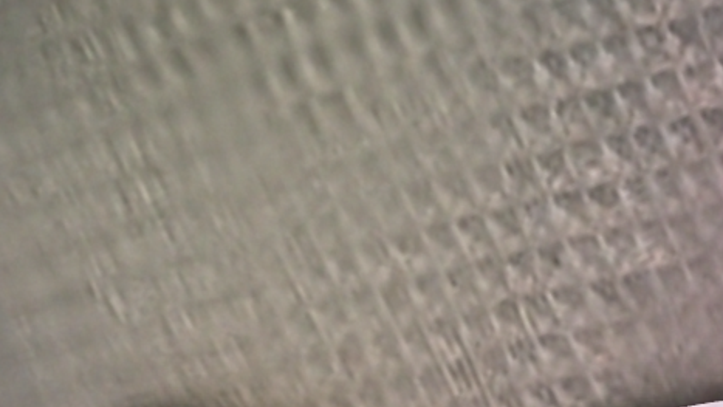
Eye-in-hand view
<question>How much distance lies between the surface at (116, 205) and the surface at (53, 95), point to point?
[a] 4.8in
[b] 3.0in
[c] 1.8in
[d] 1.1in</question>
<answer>d</answer>
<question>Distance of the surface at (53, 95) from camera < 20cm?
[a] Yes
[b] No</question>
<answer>b</answer>
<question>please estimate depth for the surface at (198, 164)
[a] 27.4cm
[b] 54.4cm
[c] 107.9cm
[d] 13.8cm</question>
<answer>a</answer>
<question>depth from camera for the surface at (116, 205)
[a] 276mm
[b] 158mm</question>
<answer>a</answer>
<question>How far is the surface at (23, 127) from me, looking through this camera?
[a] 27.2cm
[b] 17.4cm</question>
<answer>a</answer>
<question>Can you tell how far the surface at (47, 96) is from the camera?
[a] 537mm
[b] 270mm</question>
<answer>b</answer>
